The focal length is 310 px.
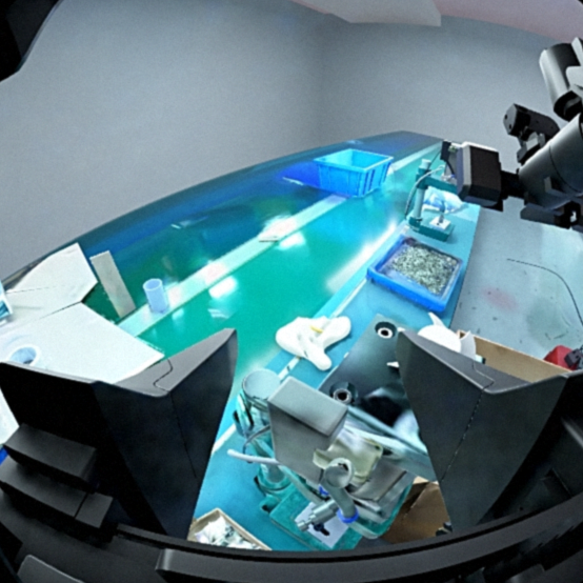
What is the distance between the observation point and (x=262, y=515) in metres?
0.367

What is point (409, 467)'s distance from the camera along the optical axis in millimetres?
122

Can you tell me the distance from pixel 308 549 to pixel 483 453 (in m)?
0.422

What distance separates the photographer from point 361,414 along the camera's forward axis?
0.425ft

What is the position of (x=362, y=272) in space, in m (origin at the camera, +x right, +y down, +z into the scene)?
(0.206, -0.056, 0.873)

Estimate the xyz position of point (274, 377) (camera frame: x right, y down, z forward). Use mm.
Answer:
(-15, 72, 251)

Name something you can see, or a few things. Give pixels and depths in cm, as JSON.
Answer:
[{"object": "crumpled white glove", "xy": [313, 342], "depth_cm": 64.8}, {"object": "blue bin", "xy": [338, 177], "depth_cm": 138.7}]

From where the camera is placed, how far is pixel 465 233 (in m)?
1.118

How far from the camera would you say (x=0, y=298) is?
65.4cm

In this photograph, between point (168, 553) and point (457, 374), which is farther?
point (457, 374)

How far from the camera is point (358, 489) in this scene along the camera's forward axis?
0.179m

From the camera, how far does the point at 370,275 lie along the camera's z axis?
0.817 m

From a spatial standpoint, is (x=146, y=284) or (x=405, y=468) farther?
(x=146, y=284)

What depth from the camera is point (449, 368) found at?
7.2cm

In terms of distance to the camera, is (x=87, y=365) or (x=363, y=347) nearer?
(x=363, y=347)

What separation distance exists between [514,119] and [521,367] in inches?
25.14

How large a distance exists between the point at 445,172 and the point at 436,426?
3.594 ft

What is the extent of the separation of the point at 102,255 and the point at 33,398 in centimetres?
71.6
